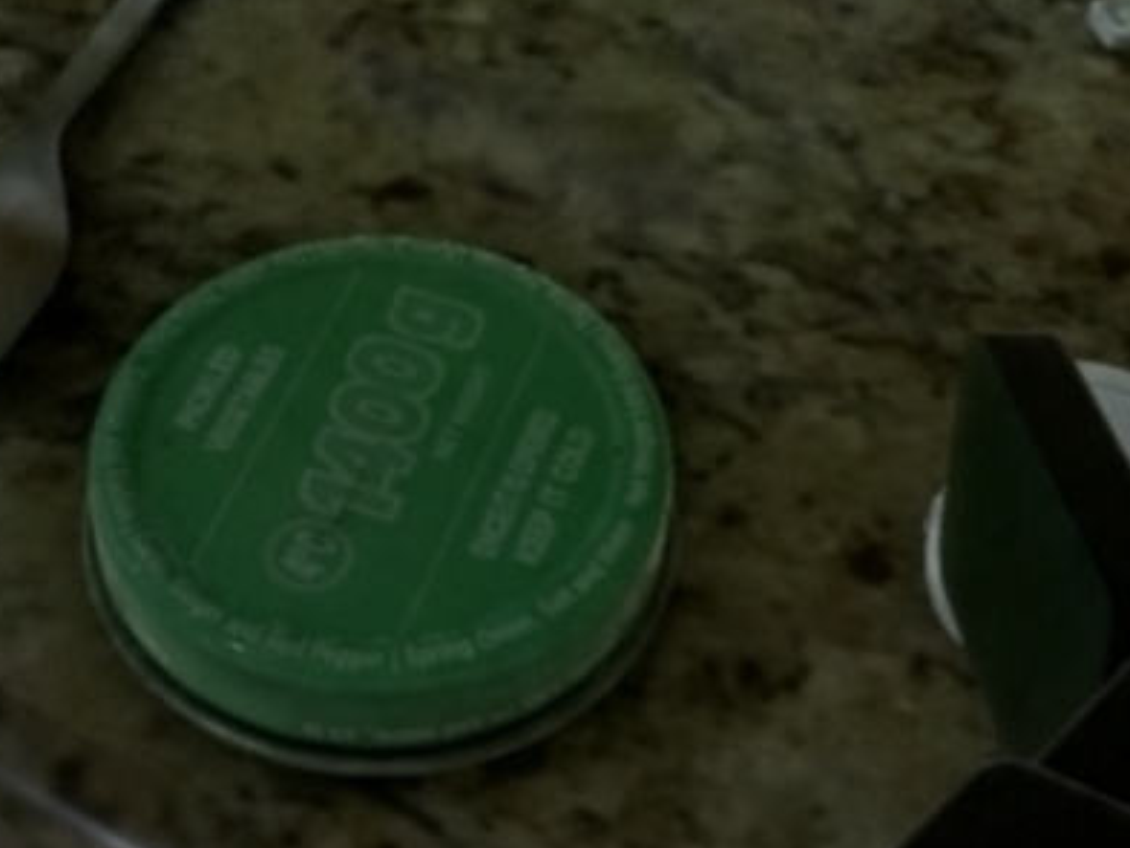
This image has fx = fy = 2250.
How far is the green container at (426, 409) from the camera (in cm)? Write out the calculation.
Physical size ≈ 7.0 cm
Edge pixels: (83, 505), (674, 505)
Size in pixels = 674 - 83 = 591 px
Depth = focal length × physical size / size in pixels = 2250 × 7.0 / 591 = 26.6 cm
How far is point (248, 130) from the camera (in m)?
0.336
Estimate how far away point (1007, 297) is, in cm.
31.1
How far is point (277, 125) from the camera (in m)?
0.336
